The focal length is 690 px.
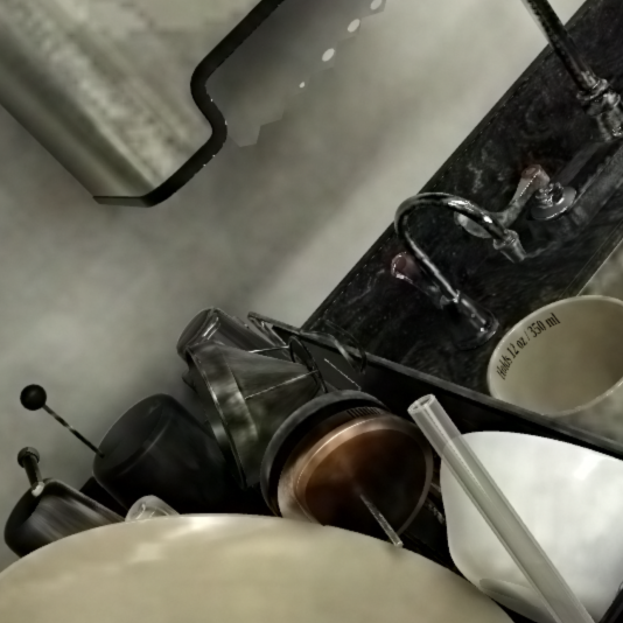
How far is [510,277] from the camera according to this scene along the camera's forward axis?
0.702m

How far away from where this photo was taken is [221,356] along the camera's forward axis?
43.9 cm

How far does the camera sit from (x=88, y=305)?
0.575 metres

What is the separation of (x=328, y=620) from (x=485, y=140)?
1.714ft

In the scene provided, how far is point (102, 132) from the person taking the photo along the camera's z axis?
38.3 cm

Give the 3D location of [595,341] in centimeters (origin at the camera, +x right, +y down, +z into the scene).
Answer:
(17.5, 1.7, 47.8)

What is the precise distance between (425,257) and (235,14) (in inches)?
11.70

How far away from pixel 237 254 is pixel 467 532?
0.377m

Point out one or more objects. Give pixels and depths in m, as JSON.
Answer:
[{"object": "round brown container", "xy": [337, 446], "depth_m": 0.382}]

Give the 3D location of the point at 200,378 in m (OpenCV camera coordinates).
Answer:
(-0.086, 0.049, 0.508)

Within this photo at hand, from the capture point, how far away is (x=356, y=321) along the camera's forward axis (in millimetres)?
686

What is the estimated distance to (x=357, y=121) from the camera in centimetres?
67.1

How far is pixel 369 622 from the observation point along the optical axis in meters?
0.345

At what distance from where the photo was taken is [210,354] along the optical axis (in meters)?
0.442
